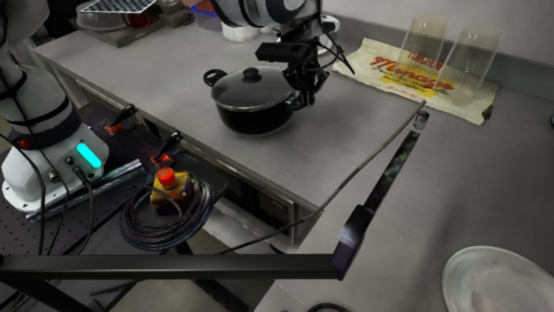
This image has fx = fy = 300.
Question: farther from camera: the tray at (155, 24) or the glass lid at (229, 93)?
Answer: tray

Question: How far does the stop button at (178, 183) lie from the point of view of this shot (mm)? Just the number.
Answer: 662

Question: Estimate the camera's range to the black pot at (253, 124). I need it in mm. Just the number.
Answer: 822

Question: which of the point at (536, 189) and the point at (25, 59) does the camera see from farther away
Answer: point at (25, 59)

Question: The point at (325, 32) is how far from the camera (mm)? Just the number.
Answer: 612

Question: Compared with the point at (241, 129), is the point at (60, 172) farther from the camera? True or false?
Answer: false

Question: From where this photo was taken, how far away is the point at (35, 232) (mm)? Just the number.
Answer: 644

